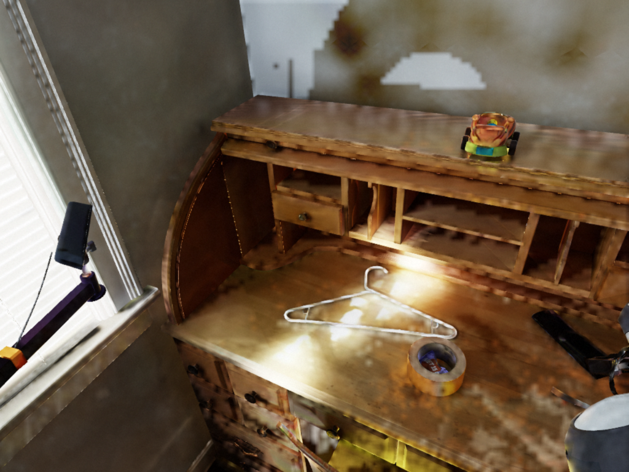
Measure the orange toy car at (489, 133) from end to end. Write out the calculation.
Real size ~ 10.4 cm
Edges: (466, 128), (518, 141)
Size in the image = sqrt((518 - 466)**2 + (141 - 128)**2) = 54 px
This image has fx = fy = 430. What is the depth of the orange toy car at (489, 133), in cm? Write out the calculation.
Distance = focal length * real size / size in the image = 430 * 10.4 / 54 = 82.8 cm
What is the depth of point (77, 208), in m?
0.686
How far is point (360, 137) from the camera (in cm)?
92.6
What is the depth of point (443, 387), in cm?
85.8
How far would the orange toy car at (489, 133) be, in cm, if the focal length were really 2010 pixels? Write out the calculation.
Distance = focal length * real size / size in the image = 2010 * 10.4 / 54 = 387.1 cm
